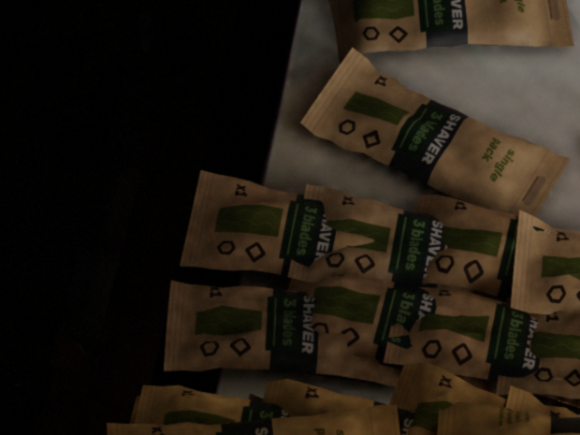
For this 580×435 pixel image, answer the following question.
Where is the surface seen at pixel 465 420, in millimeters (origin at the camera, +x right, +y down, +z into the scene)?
(93, 107, 1296)

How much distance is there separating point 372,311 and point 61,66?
2.072ft

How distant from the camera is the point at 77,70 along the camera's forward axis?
197.1 centimetres

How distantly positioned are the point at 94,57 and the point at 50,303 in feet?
0.77

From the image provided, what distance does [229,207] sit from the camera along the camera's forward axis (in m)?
1.45

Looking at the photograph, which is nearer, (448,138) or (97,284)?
(448,138)

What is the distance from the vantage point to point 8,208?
6.222ft

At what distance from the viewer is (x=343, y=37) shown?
5.084ft

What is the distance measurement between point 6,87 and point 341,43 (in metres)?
0.49

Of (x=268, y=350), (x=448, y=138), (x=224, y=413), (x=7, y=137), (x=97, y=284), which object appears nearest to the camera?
(x=224, y=413)

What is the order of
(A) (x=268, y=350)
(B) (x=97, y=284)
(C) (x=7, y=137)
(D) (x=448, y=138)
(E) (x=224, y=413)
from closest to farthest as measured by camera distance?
(E) (x=224, y=413) → (A) (x=268, y=350) → (D) (x=448, y=138) → (C) (x=7, y=137) → (B) (x=97, y=284)

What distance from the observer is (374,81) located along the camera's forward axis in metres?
1.52

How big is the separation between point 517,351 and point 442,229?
0.309ft

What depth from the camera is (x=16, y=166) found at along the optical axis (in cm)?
191.8

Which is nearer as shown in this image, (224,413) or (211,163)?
(224,413)

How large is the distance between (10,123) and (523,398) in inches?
29.24

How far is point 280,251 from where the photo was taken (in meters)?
1.44

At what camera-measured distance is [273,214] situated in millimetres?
1444

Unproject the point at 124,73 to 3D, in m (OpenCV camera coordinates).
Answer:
(-0.132, -0.115, 1.973)

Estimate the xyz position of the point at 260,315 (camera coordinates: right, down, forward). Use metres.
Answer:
(-0.017, 0.056, 1.407)

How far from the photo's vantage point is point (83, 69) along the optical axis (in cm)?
197.2

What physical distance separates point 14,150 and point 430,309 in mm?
602
